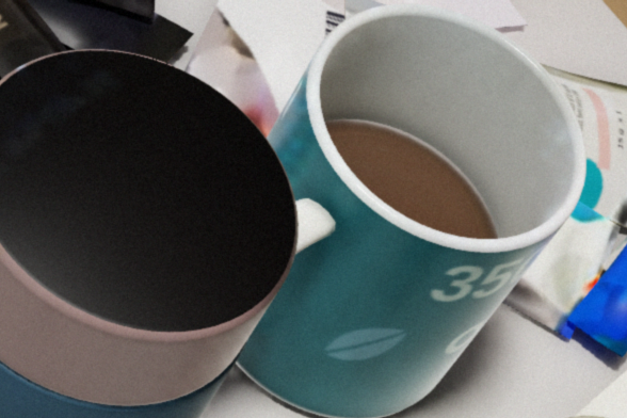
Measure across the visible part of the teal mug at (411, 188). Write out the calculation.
True size ≈ 11.9 cm
Edges: (288, 404), (501, 32)
Apparent size = √((501 − 288)² + (404 − 32)²) = 429 px
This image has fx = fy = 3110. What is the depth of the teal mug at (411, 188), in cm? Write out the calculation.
Depth = focal length × true size ÷ apparent size = 3110 × 11.9 ÷ 429 = 86.3 cm
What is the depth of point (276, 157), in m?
0.73
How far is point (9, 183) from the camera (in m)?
0.69
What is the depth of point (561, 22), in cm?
100.1
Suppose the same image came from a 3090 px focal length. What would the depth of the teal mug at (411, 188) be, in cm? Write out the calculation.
Depth = focal length × true size ÷ apparent size = 3090 × 11.9 ÷ 429 = 85.7 cm
